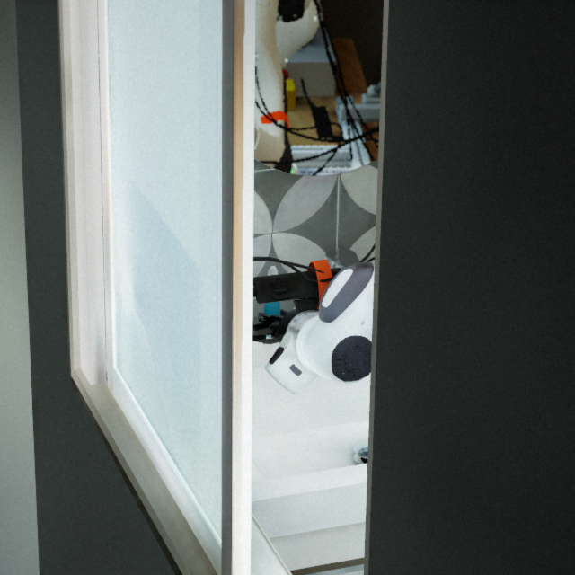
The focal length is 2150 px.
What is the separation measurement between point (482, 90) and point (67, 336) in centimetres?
162.9

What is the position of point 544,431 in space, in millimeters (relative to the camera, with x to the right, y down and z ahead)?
(185, 104, 1551)

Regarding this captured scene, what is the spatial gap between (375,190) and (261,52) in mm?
334

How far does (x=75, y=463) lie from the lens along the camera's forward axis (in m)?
3.194

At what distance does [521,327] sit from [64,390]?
5.626 ft

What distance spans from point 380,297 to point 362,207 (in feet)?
5.505

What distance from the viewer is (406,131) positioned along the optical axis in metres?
1.734

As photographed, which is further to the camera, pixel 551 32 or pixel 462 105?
pixel 462 105

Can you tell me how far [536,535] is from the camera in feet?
5.210

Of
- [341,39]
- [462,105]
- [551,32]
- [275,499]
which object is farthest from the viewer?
[341,39]

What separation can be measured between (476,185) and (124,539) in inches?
56.63

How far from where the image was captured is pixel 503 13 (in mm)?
1524

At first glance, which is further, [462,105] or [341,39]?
[341,39]

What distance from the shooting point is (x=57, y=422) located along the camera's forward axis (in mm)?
3279

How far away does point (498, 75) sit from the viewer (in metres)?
1.547

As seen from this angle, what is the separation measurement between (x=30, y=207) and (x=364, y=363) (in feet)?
1.895

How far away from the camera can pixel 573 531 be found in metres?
1.525

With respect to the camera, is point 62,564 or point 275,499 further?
point 62,564

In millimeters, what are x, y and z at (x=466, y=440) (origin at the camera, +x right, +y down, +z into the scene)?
(142, 121, 1696)

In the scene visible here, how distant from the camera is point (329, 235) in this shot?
3.516 metres

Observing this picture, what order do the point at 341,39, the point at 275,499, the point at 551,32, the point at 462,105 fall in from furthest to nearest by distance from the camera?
the point at 341,39 > the point at 275,499 > the point at 462,105 > the point at 551,32

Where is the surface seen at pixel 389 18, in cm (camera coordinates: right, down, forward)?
(8.2, -21.8, 173.7)

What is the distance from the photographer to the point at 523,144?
152.1 centimetres
